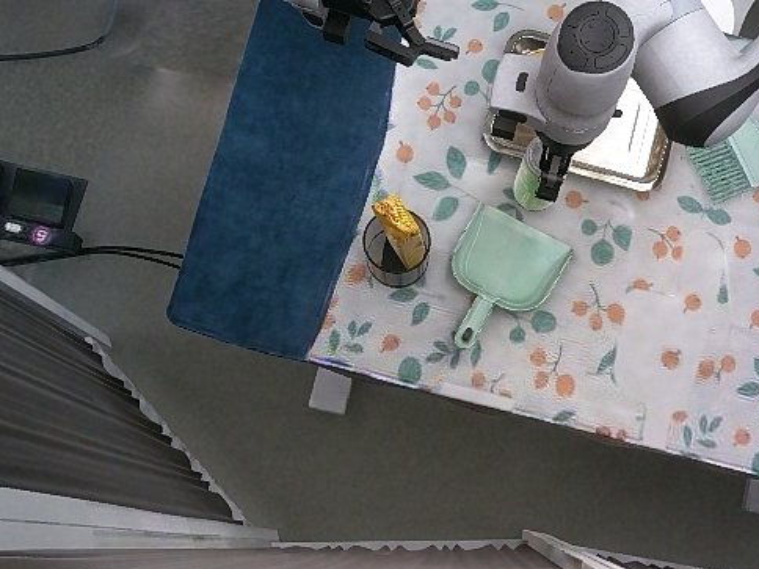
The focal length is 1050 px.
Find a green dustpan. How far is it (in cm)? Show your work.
Position in the image: (521, 257)
Edges: (451, 262), (534, 308)
Span in the image = √((534 − 451)² + (308 − 262)²) = 95 px
Actual span ≈ 12.3 cm
Distance = focal length × actual span / span in the image = 1050 × 12.3 / 95 = 135.9 cm
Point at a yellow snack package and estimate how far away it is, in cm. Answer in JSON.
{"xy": [386, 209], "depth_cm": 122.3}
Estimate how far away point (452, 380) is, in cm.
135.7
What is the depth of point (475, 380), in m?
1.360
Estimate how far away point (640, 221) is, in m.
1.421
